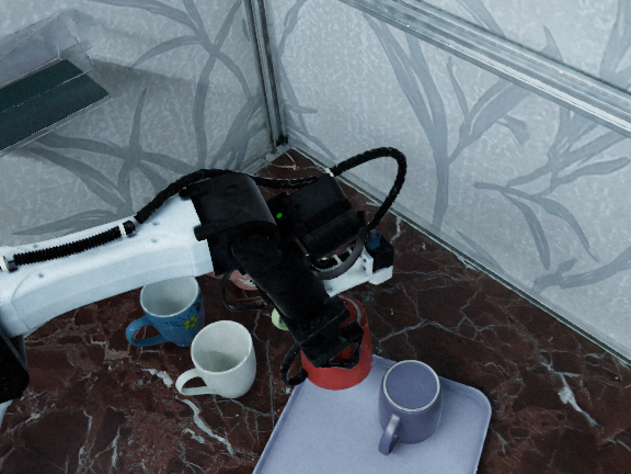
Looking through the camera, the white mug at pixel (228, 346) is about 93 cm away.
The segment joining the spot at pixel (187, 181) and the white mug at pixel (228, 346) has a length of 40 cm.
The depth gap between the spot at pixel (187, 181) and the farther purple grey mug at pixel (414, 391) is 22 cm.
distance from the purple grey mug at pixel (414, 391) to the spot at pixel (466, 314) is roughly 21 cm
From the lens, the spot at pixel (466, 314) is about 99 cm away.
The z-distance from the camera to the spot at pixel (381, 417) is 85 cm.
From where the picture was taken, the spot at pixel (58, 472) is about 88 cm away.
